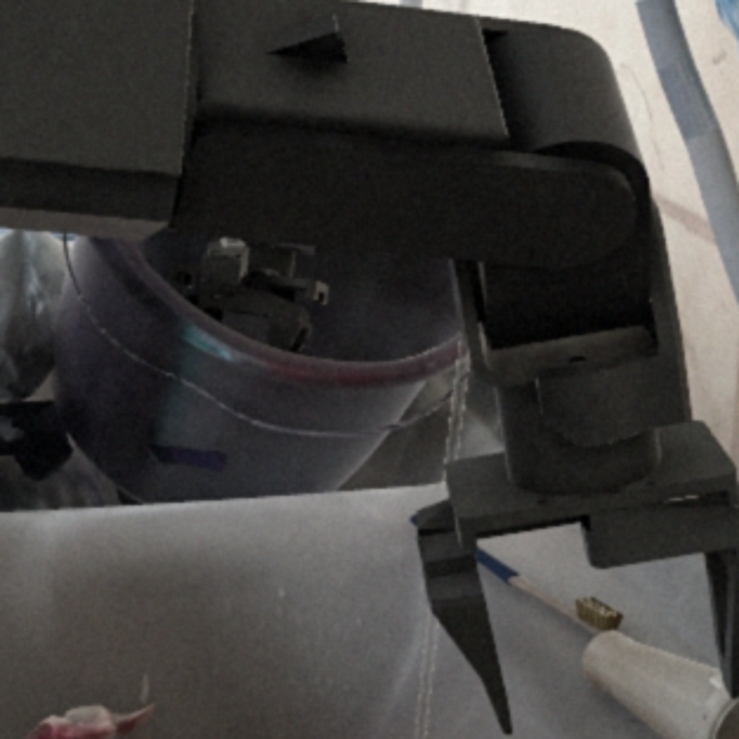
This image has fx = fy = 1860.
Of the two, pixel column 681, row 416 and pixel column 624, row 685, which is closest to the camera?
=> pixel column 681, row 416
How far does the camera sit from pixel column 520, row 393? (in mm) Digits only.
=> 673
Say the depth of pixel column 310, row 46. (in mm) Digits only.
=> 584
